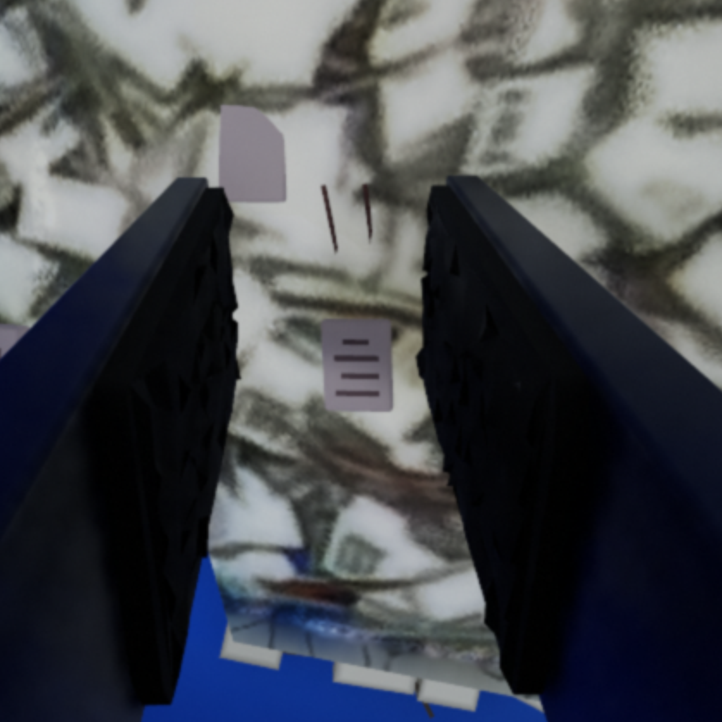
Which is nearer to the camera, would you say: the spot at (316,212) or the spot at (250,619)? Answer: The spot at (316,212)
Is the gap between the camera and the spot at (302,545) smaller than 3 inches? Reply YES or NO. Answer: NO
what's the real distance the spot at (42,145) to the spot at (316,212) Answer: 2 inches
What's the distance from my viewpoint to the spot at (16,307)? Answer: 5 inches
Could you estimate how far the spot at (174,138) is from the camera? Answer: 4 inches
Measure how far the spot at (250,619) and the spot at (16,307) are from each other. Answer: 3 inches
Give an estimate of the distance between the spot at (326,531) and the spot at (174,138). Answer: 3 inches
